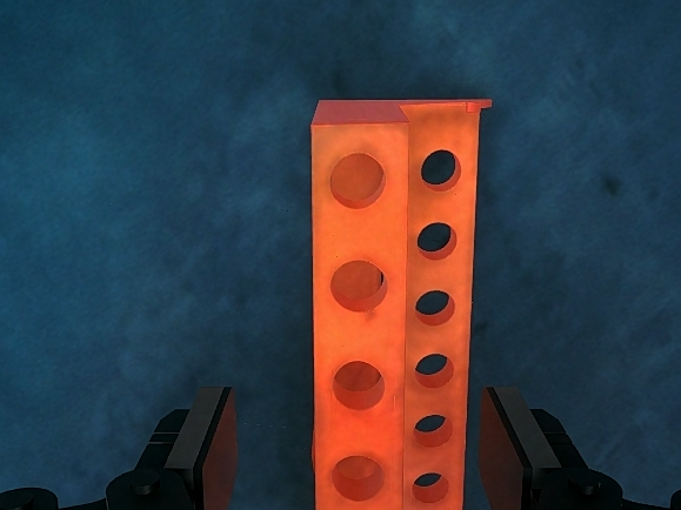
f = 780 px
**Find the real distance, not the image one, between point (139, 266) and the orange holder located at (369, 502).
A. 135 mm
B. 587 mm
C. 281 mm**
A.

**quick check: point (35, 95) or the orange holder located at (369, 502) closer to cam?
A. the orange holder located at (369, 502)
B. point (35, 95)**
A.

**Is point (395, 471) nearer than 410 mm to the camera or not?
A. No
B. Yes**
B.

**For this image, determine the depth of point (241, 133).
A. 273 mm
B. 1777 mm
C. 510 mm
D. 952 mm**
A.

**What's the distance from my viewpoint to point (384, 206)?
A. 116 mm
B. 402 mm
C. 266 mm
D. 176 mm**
D.

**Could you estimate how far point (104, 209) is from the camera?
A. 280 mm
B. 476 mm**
A.

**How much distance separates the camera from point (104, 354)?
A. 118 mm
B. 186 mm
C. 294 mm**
C.

